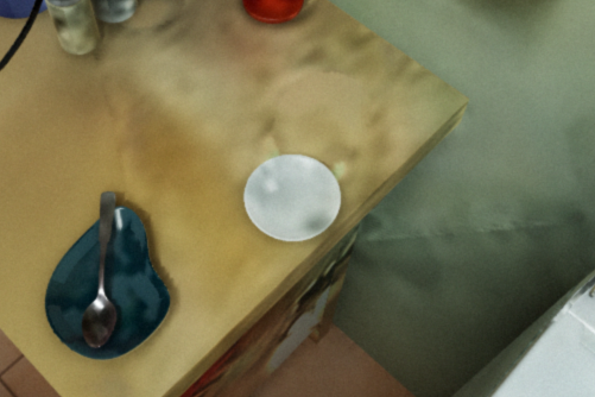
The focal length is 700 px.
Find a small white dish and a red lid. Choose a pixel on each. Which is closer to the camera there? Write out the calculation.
Small white dish: pixel (305, 184), depth ~ 71.5 cm
Red lid: pixel (263, 1), depth ~ 82.3 cm
Depths: 71.5 < 82.3
Answer: small white dish
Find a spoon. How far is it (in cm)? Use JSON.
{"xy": [97, 327], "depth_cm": 63.8}
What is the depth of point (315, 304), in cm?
128.3
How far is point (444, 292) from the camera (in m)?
1.11
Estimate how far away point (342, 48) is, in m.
0.80
